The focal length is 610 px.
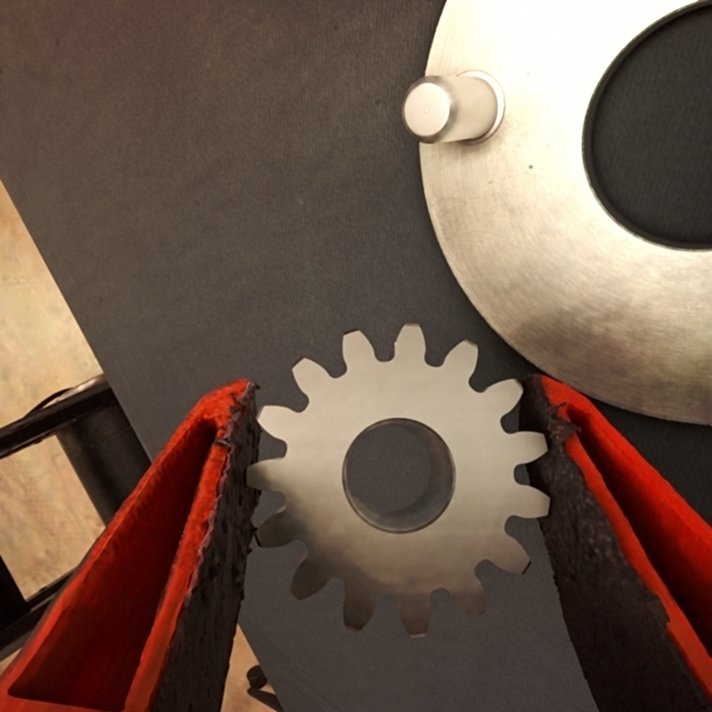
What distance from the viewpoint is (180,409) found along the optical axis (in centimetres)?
28.2

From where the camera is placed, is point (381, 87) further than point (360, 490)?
No

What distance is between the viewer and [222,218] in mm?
226

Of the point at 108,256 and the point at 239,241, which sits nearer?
the point at 239,241

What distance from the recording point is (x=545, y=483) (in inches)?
3.40

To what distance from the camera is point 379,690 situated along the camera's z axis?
271mm

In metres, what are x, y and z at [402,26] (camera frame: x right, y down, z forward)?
(0.013, -0.090, 0.165)

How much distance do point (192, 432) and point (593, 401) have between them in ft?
0.404

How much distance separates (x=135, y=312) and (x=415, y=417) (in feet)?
0.729

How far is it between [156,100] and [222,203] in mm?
46

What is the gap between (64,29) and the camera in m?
0.239

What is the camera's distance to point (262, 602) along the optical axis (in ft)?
0.981

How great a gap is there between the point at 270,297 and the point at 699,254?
0.141 metres

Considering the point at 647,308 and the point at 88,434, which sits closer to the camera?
the point at 647,308

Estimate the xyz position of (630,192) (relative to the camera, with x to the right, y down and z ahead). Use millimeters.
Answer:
(67, -40, 148)

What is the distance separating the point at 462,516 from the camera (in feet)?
0.270

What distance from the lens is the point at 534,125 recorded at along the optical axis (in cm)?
14.8
